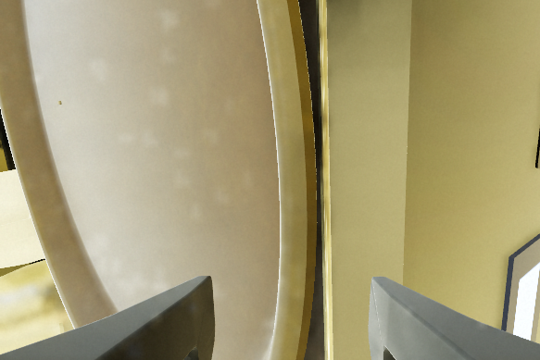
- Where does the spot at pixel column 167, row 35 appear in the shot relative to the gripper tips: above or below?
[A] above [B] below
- [A] above
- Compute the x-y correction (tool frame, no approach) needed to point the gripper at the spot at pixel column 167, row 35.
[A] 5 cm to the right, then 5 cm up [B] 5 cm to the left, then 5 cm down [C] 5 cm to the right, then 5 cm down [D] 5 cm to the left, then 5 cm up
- [D] 5 cm to the left, then 5 cm up
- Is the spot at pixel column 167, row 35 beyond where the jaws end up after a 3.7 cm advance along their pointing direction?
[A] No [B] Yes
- [B] Yes
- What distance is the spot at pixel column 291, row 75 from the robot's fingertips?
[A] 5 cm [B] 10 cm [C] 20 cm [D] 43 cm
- [A] 5 cm
